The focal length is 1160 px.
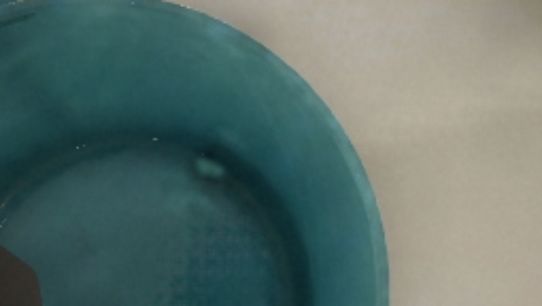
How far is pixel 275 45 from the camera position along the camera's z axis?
257 mm

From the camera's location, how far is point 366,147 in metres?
0.252

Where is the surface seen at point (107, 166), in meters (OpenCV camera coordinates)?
(-0.034, 0.003, 0.249)

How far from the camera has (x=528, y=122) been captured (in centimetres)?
25.2

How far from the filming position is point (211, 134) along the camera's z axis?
0.243 meters

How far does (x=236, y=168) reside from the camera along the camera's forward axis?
246 millimetres

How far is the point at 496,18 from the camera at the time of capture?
0.257 meters

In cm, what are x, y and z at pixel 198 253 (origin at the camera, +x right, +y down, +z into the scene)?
(-1.5, 2.1, 24.5)

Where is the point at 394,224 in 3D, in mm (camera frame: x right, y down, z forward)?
(26, 15, 248)

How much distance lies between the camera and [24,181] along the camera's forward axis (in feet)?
0.811

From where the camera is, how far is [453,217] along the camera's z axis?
24.8 centimetres

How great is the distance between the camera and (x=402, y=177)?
0.250 metres
